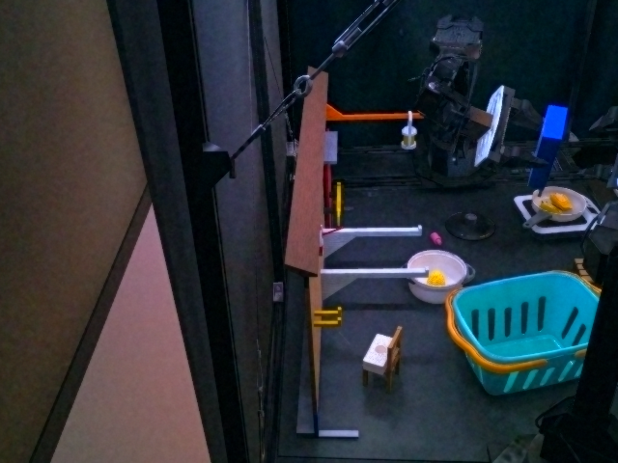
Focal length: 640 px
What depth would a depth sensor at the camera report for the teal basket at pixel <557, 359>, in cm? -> 102.1 centimeters
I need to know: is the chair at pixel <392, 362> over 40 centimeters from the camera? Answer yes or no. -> yes
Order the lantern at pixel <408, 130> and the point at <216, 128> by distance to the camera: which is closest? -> the point at <216, 128>
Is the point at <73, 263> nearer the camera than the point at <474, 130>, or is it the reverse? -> the point at <474, 130>
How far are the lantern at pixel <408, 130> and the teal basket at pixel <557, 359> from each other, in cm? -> 53.9 centimeters
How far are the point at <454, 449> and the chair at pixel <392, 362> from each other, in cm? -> 16.6 centimeters
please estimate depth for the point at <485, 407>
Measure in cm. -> 107.0 centimeters
